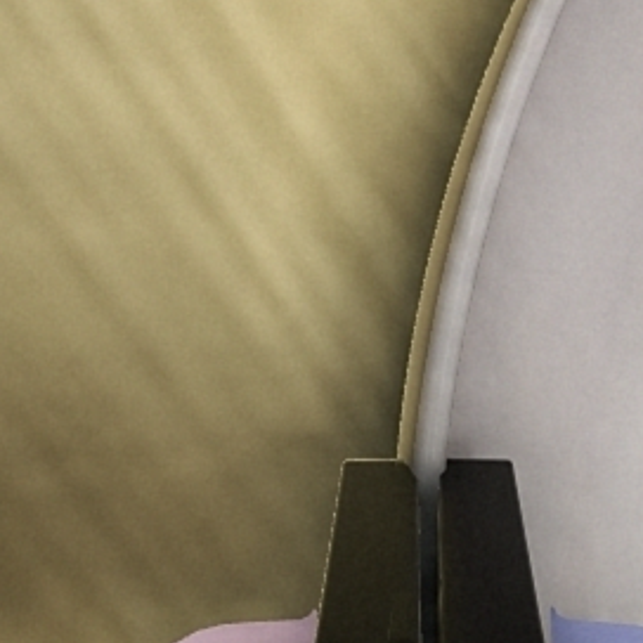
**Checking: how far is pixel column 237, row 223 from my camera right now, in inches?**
Depth: 4.8 inches.

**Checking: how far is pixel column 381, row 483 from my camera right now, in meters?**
Roughly 0.103 meters from the viewpoint.

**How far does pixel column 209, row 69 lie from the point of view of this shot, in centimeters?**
It's 11.9 centimeters away.

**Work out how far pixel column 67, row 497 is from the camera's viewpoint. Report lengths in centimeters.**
11.7 centimeters.

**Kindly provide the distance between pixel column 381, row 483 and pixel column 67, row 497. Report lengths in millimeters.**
Looks like 33 millimeters.

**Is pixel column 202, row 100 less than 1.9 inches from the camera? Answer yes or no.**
No.

